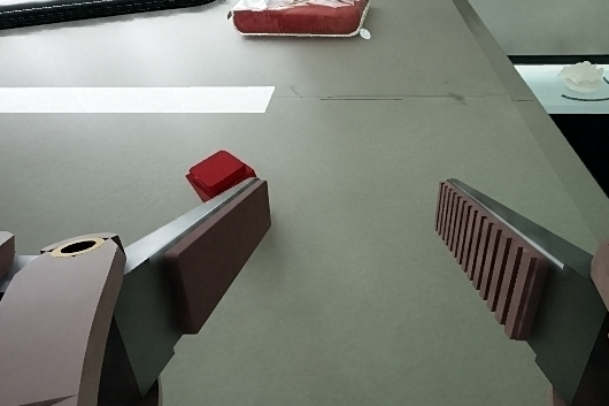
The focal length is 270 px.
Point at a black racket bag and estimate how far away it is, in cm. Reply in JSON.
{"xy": [7, 12], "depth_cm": 46.0}
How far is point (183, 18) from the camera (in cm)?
48.7
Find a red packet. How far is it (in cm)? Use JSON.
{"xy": [256, 7], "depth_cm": 40.5}
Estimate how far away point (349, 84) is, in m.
0.321
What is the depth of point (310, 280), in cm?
17.0
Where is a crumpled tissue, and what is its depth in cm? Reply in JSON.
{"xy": [585, 74], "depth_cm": 80.6}
